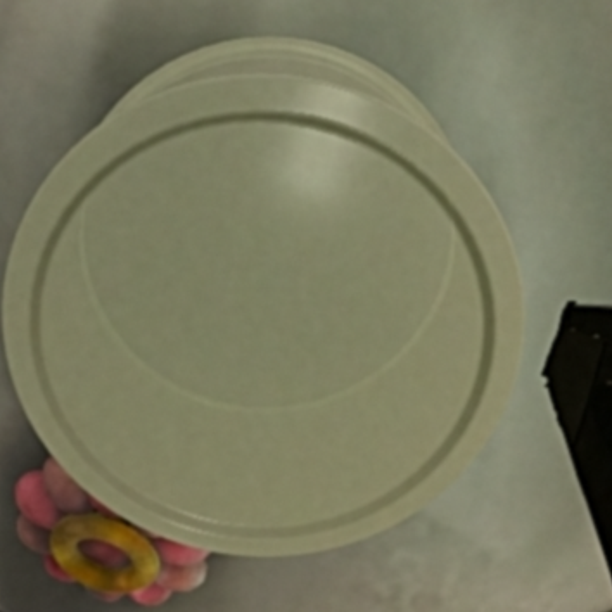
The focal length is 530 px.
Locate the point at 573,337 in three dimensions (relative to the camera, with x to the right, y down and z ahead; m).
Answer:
(0.039, 0.005, 0.071)

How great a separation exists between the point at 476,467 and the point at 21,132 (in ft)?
0.571

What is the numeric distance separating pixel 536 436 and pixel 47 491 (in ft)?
0.522

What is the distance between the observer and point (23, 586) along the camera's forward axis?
18.8cm

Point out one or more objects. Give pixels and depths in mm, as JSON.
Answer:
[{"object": "plastic tub", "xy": [293, 287], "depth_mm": 73}]

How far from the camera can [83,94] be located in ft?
0.392

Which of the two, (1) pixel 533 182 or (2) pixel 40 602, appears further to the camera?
(2) pixel 40 602

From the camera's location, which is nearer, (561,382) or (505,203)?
(561,382)

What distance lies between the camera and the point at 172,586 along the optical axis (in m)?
0.158

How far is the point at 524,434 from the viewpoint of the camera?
16.5 centimetres

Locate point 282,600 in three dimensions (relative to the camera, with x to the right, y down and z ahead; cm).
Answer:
(-0.8, 11.9, 19.0)

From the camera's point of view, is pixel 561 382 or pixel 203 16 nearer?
pixel 561 382

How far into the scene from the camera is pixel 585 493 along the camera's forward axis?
66 mm

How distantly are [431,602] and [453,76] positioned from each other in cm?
19.8

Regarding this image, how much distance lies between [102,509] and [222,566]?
2.34 inches

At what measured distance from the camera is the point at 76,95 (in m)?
0.119

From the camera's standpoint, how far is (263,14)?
115mm

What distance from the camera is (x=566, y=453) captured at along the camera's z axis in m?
0.170
